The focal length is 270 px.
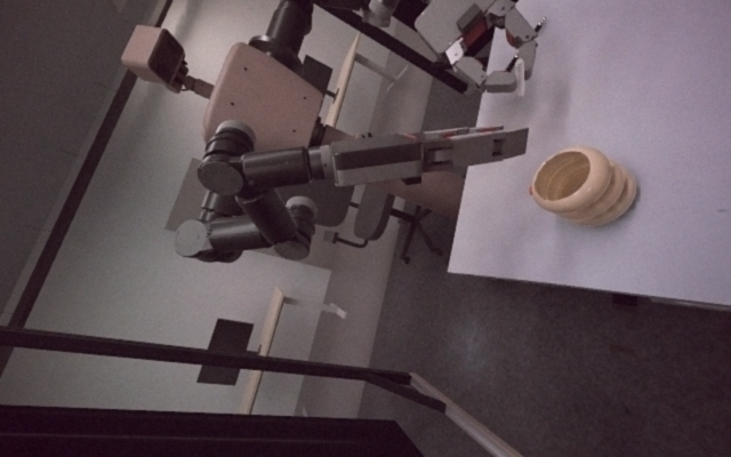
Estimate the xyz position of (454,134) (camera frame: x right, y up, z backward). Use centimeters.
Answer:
(13.7, 14.6, -41.5)

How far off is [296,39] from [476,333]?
1.405 meters

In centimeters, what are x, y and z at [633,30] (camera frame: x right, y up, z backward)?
(46.4, 34.3, -46.3)

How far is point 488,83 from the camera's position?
50.2 cm

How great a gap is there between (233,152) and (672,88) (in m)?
0.638

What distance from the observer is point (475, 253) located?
25.14 inches

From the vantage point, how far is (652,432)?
71.5cm

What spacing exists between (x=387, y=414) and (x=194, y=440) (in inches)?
44.25

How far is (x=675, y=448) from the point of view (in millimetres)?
674

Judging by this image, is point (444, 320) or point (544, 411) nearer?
point (544, 411)

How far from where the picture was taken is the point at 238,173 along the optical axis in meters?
0.362

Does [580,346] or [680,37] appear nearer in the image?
[680,37]

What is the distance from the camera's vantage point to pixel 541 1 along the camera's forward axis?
2.254 feet

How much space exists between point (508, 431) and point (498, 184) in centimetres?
101.0

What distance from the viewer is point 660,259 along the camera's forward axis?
1.142 feet

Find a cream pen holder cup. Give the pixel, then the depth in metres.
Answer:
(575, 179), 0.466 metres

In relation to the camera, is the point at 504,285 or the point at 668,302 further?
the point at 504,285

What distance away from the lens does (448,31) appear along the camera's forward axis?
0.541 m
